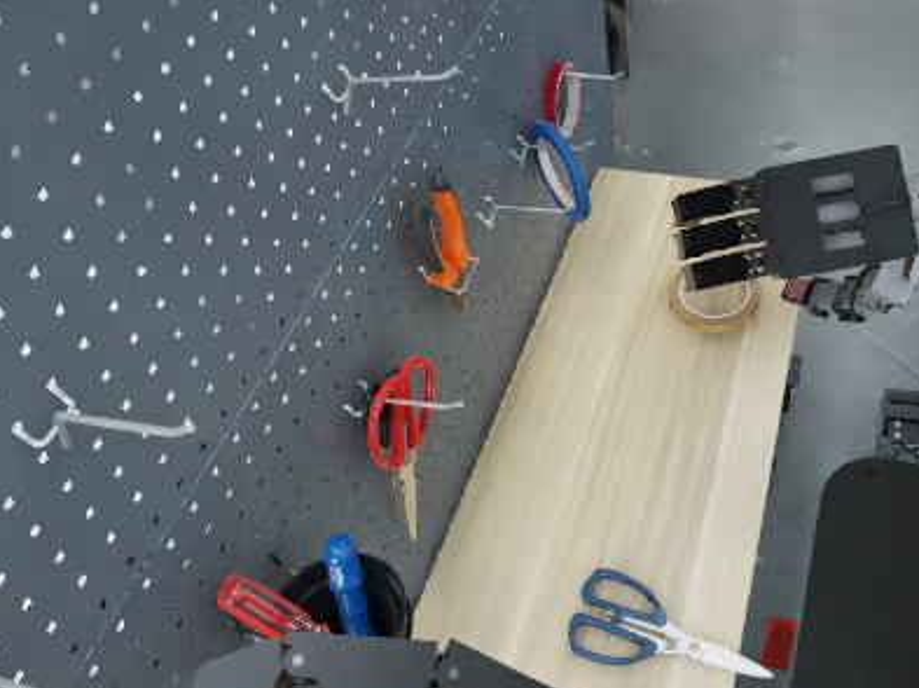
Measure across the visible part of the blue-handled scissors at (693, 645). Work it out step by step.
Real size ~ 14.6 cm
Opposite edges: (609, 617), (771, 671)
Size in the image = sqrt((771 - 609)**2 + (671 - 617)**2) = 171 px
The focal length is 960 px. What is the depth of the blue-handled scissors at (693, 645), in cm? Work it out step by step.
Distance from the camera = focal length * real size / size in the image = 960 * 14.6 / 171 = 82.0 cm
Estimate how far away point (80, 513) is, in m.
0.483
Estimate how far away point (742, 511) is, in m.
0.947
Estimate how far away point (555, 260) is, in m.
1.231
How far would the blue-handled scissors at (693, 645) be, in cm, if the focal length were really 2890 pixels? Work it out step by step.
Distance from the camera = focal length * real size / size in the image = 2890 * 14.6 / 171 = 246.7 cm
